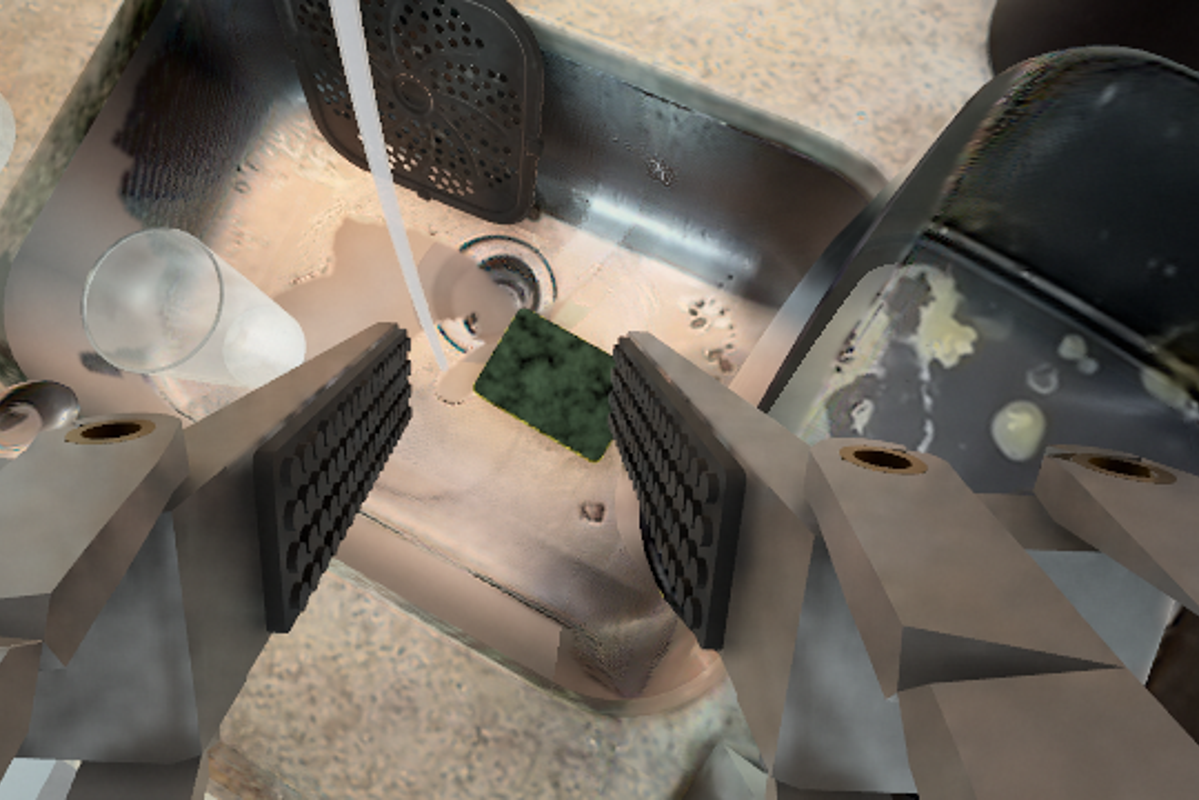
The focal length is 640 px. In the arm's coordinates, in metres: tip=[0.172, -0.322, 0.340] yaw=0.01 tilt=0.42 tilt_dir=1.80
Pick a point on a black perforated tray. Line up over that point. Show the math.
Black perforated tray: pixel (502, 25)
Where the gripper would land: (559, 455)
Gap right in the image ~ -0.030 m
Gap up in the image ~ 0.215 m
Image right, in the arm's axes = (cos(yaw), sin(yaw)) = (cos(0.01), sin(0.01)) = (1.000, 0.010)
Image up, in the arm's axes = (-sin(yaw), cos(yaw)) = (-0.010, 1.000)
Move = gap right * image right + gap up * image up = -0.030 * (1.000, 0.010) + 0.215 * (-0.010, 1.000) = (-0.032, 0.215) m
New position = tip + move = (0.172, -0.322) + (-0.032, 0.215) = (0.140, -0.107) m
Distance to move = sqrt((-0.032)**2 + 0.215**2) = 0.217 m
Lined up already (within 0.02 m)? 0.217 >= 0.02, so no
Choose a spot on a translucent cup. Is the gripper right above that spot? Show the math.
Translucent cup: pixel (156, 330)
Where the gripper would land: (559, 455)
Gap right in the image ~ -0.260 m
Gap up in the image ~ 0.070 m
Image right, in the arm's axes = (cos(yaw), sin(yaw)) = (cos(0.01), sin(0.01)) = (1.000, 0.010)
Image up, in the arm's axes = (-sin(yaw), cos(yaw)) = (-0.010, 1.000)
Move = gap right * image right + gap up * image up = -0.260 * (1.000, 0.010) + 0.070 * (-0.010, 1.000) = (-0.261, 0.067) m
New position = tip + move = (0.172, -0.322) + (-0.261, 0.067) = (-0.089, -0.255) m
Distance to move = sqrt((-0.261)**2 + 0.067**2) = 0.269 m
Lined up (within 0.02 m)? 0.269 >= 0.02, so no
